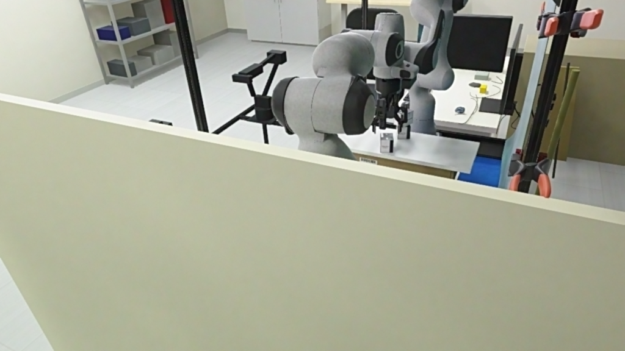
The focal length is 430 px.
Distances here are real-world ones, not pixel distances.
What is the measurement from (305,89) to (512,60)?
1595mm

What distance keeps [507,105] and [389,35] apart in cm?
146.5

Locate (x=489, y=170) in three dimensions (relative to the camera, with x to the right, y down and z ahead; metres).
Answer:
(0.739, -0.019, 1.806)

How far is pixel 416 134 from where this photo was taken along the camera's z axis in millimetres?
1719

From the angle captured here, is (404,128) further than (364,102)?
Yes

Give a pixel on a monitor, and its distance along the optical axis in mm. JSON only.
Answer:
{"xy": [513, 74], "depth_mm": 2244}

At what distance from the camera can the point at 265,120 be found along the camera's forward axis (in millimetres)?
2284

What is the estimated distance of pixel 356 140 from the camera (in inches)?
66.91

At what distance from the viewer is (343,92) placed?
0.828 metres

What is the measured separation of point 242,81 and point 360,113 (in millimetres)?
1354

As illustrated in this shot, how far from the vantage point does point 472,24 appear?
2782 millimetres

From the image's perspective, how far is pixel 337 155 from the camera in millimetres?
895

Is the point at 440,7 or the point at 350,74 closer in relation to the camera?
the point at 350,74

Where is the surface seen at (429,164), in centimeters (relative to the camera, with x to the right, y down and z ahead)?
(41.6, -4.0, 153.0)

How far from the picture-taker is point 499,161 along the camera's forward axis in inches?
72.58

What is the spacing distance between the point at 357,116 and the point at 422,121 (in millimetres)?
1183

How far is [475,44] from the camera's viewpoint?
283.2 centimetres

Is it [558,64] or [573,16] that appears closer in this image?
[573,16]
